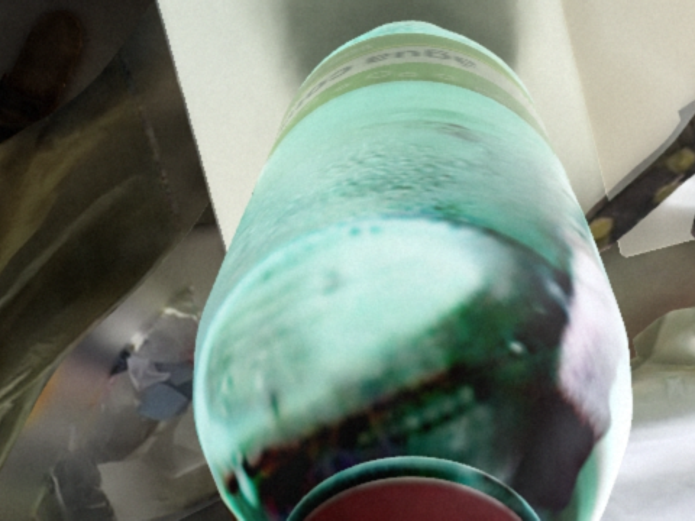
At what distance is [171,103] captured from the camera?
614 millimetres

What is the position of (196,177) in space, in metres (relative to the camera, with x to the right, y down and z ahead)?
(-0.085, -0.047, 0.588)

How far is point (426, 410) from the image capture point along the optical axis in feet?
0.394

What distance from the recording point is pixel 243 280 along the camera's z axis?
0.143 meters

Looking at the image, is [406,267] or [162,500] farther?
[162,500]

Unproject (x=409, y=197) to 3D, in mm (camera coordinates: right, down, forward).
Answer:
(8, -9, 142)

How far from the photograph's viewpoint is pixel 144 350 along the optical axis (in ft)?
2.435

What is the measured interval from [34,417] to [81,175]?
0.754 feet

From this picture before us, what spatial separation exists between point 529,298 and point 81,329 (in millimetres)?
443

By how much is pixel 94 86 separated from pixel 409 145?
1.823 ft

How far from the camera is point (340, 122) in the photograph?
184 millimetres

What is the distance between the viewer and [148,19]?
2.104 feet

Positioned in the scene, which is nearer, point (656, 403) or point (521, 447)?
point (521, 447)

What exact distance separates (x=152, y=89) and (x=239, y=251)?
1.615 ft

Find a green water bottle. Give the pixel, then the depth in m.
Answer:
(359, 366), 0.123 m

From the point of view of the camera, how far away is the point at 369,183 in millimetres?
147

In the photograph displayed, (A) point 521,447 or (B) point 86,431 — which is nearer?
(A) point 521,447

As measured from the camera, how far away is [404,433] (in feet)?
0.391
